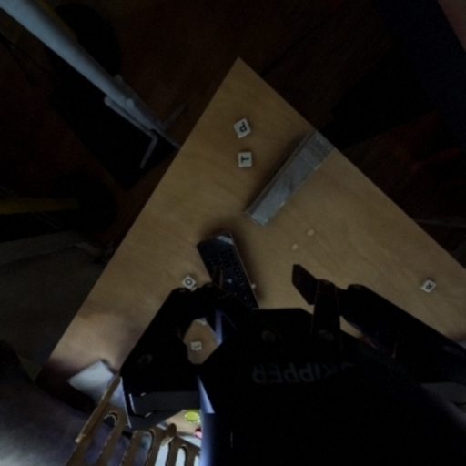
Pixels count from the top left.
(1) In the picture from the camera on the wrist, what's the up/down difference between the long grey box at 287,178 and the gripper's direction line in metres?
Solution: up: 0.099 metres
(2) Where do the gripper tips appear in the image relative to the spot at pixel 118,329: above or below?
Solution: above
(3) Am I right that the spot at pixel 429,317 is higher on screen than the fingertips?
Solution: nope
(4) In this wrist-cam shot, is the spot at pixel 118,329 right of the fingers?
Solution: nope
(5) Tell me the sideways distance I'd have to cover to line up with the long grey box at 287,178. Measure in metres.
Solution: right: 0.041 metres
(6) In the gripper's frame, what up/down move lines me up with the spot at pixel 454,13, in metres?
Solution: up: 0.316 metres
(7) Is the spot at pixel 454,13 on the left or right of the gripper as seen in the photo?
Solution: right
